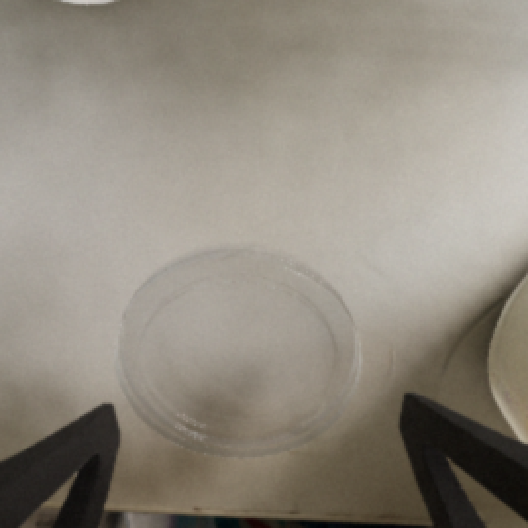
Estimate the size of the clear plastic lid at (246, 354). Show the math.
Actual span ≈ 12.0 cm
Edge pixels: (114, 354), (361, 354)
Apparent span = 361 − 114 = 247 px
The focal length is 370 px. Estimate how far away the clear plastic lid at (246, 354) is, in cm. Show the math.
Distance = focal length × actual span ÷ apparent span = 370 × 12.0 ÷ 247 = 18.0 cm
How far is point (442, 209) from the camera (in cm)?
16.0
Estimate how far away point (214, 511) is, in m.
0.260
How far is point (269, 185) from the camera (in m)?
0.156
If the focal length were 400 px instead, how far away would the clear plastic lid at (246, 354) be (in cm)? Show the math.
Distance = focal length × actual span ÷ apparent span = 400 × 12.0 ÷ 247 = 19.4 cm
